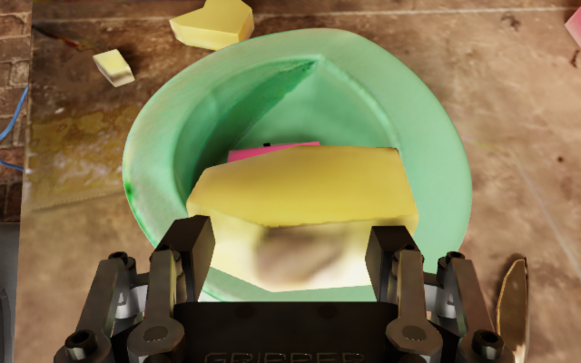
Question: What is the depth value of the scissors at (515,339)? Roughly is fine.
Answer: About 38cm

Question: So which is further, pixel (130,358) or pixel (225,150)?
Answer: Pixel (225,150)

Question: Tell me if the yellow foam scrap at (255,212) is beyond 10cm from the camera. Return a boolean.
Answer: True

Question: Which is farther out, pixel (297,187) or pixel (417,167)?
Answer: Pixel (417,167)

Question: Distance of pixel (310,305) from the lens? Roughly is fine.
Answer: About 10cm

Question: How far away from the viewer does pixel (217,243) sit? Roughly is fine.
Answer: About 17cm

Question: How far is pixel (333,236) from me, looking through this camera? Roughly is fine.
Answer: About 15cm

